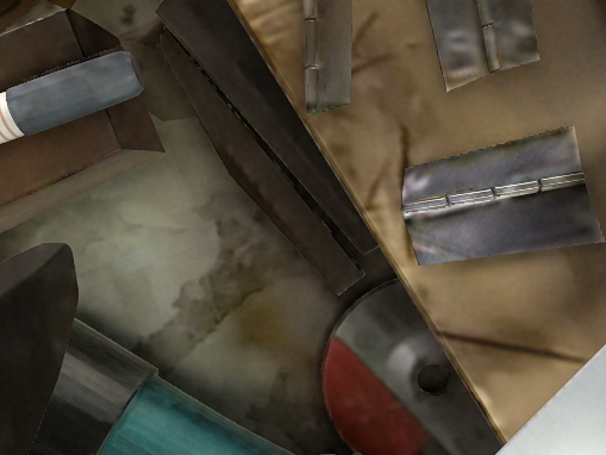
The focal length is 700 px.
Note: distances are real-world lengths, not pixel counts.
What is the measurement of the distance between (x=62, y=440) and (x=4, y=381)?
0.203 m

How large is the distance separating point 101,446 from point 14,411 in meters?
0.196

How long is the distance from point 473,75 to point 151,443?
18.0 centimetres

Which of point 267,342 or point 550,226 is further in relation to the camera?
point 267,342

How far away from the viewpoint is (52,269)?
0.098 metres

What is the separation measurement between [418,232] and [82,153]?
0.129m

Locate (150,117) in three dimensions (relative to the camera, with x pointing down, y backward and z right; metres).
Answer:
(-0.051, -0.323, -0.070)

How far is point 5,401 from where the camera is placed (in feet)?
0.281

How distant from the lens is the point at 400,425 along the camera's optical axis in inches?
12.80

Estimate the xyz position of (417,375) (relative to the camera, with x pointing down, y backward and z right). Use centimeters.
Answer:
(6.8, -32.4, 5.3)

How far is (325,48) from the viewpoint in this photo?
0.676 ft

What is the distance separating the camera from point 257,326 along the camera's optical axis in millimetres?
333

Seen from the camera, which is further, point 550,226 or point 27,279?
point 550,226

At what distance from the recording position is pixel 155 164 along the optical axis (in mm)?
332

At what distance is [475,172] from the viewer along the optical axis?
206mm

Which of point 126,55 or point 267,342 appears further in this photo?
point 267,342

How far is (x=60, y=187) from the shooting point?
0.914 ft
